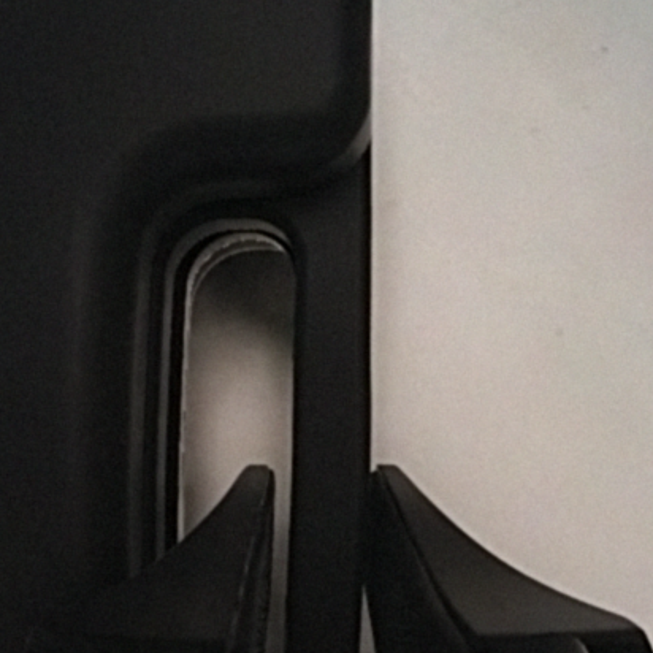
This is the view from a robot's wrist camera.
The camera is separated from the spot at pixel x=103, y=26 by 10.0 cm.
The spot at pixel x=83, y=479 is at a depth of 8.6 cm.
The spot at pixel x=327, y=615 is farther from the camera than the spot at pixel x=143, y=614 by 4.1 cm.
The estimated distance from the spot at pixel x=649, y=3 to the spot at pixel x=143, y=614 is 21.6 cm.
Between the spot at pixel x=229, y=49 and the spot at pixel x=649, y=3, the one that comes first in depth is the spot at pixel x=229, y=49.
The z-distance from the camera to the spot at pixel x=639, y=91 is 15.8 cm.
